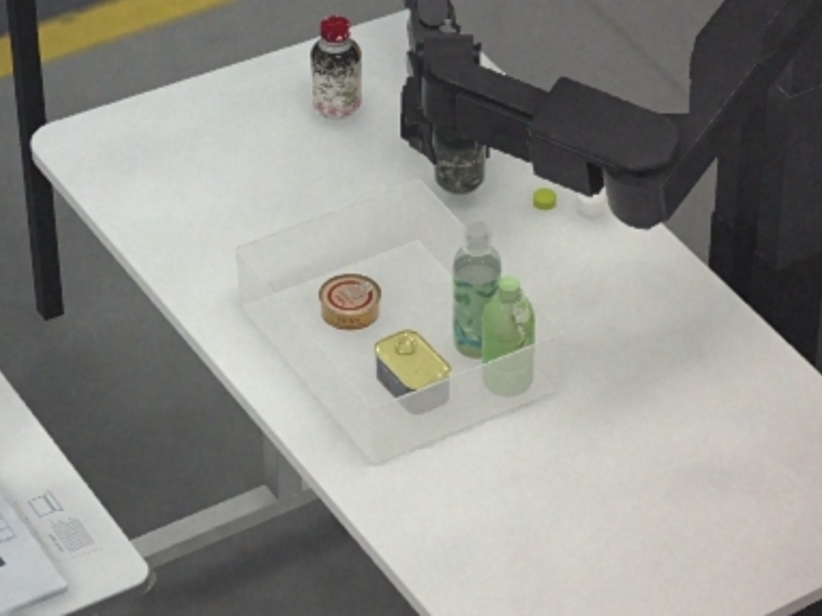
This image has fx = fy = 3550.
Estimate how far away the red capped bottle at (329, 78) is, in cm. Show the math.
True size ≈ 6.5 cm
Endpoints: (310, 78), (361, 78)
Apparent size = 361 − 310 = 51 px
Distance = focal length × true size ÷ apparent size = 3550 × 6.5 ÷ 51 = 452.5 cm
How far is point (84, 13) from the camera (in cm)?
606.1
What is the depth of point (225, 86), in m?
4.641
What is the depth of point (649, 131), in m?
3.907
